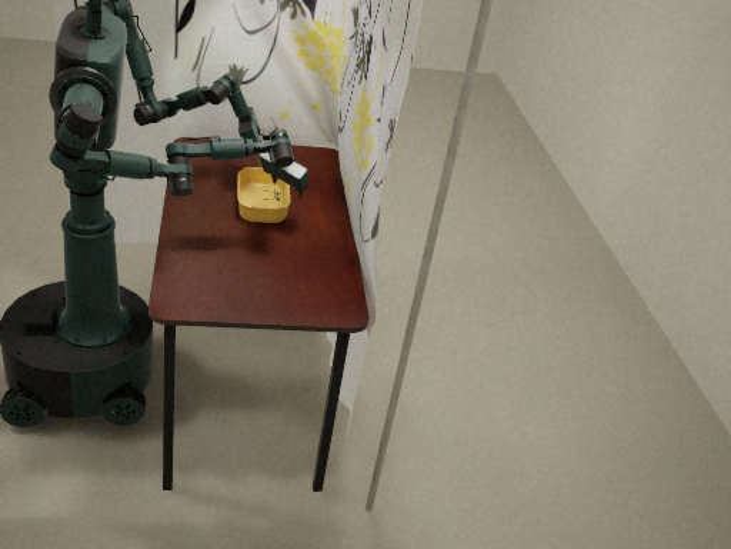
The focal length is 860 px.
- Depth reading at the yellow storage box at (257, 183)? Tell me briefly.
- From the viewpoint of this photo, the yellow storage box at (257, 183) is 2.86 metres away.
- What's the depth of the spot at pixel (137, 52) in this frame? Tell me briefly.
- The depth of the spot at pixel (137, 52) is 2.68 metres.
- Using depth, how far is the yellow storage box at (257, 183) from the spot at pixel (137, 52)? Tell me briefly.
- From the yellow storage box at (257, 183) to the spot at pixel (137, 52) it is 0.55 metres.
